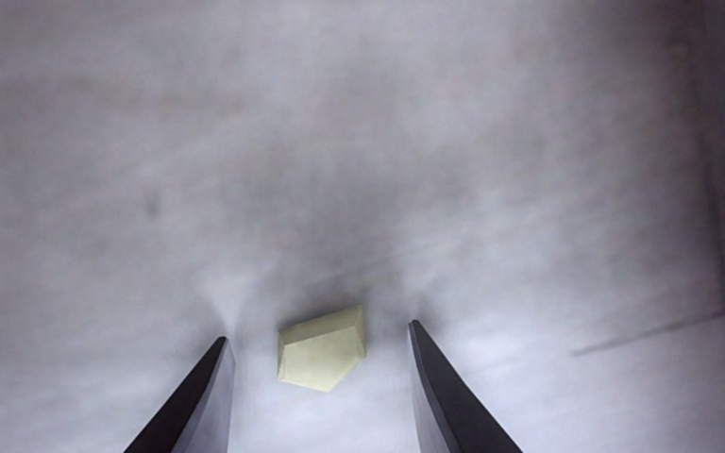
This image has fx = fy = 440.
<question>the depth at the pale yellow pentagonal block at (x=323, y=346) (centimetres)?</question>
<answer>10.7 cm</answer>
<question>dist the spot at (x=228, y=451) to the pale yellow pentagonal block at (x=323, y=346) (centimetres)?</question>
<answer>4.4 cm</answer>
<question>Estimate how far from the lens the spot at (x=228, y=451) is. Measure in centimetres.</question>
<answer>11.9 cm</answer>
